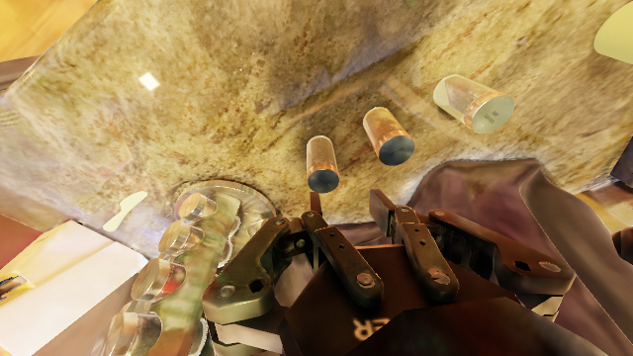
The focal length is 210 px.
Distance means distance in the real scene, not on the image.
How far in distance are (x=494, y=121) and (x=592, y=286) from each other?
0.311 m

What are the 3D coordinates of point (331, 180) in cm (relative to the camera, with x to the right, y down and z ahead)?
(2.0, 0.3, 27.7)

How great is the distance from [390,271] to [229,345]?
6.4 centimetres

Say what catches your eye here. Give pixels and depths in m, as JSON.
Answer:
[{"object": "spice jar", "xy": [196, 238], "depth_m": 0.291}, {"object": "light green knife", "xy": [118, 218], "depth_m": 0.430}]

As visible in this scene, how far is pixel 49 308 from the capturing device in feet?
1.194

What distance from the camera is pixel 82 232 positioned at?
1.440 feet

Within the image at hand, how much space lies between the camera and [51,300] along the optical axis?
0.369 m

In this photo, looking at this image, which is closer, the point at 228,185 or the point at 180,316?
the point at 180,316

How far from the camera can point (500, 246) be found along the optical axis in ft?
0.301

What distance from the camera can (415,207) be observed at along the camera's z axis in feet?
1.377

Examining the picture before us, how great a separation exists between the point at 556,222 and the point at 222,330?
0.540 m

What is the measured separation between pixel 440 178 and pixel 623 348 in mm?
269

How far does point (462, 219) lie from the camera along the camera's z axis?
11.5cm

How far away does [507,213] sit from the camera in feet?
1.171

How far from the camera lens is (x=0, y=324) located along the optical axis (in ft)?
1.038

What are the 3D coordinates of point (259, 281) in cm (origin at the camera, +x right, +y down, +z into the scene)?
(-2.1, 3.8, 7.7)

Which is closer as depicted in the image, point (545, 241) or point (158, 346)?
point (158, 346)

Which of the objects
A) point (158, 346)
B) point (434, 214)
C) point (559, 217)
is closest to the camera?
point (434, 214)
